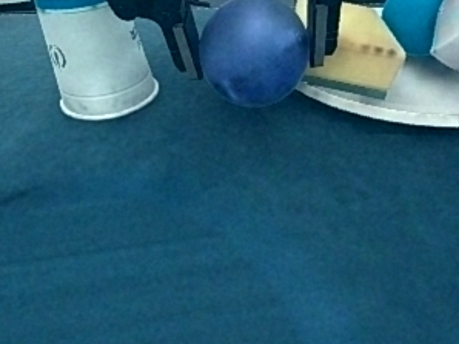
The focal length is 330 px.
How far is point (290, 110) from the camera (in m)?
0.23
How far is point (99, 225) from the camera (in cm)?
15.6
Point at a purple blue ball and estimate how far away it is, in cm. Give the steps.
Location: (251, 30)
Edges: (198, 50), (309, 50)
Size in the image = 309 - 198 = 111 px
Real size ~ 5.8 cm
Depth = focal length * real size / size in the image = 330 * 5.8 / 111 = 17.2 cm
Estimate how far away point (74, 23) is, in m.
0.20
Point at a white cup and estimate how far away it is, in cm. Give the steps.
Location: (88, 80)
Edges: (49, 52), (136, 29)
Size in the image = sqrt((136 - 49)**2 + (52 - 29)**2) = 90 px
Real size ~ 5.7 cm
Depth = focal length * real size / size in the image = 330 * 5.7 / 90 = 20.9 cm
